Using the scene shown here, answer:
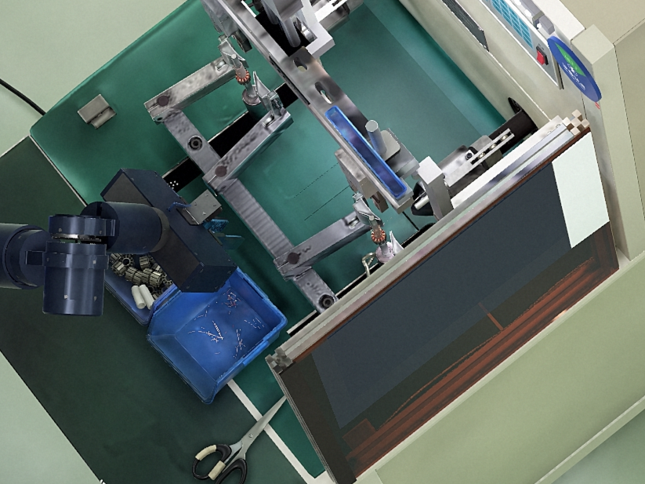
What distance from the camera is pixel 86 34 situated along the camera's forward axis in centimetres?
441.4

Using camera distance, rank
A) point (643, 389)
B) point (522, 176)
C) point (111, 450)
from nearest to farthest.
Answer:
point (522, 176) < point (111, 450) < point (643, 389)

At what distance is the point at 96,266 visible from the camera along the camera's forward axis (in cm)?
307.2

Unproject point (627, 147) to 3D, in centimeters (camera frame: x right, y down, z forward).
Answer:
(33.0, -10.2, 307.8)

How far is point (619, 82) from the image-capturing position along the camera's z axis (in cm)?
291.6

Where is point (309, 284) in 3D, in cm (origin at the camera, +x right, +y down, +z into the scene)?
(-1.6, 5.1, 338.9)

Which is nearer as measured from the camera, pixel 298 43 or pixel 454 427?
pixel 298 43

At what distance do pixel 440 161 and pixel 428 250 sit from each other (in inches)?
20.94

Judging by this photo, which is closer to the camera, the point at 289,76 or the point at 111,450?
the point at 289,76

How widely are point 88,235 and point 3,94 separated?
1360 millimetres

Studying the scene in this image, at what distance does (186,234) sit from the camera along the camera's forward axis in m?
3.220

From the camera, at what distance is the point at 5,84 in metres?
4.399

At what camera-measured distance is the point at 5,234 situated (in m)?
3.157

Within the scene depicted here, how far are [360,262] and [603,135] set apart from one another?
511 millimetres

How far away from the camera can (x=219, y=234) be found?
3.307 metres

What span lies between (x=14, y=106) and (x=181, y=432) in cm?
112.5

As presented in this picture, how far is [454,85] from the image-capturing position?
3.495 meters
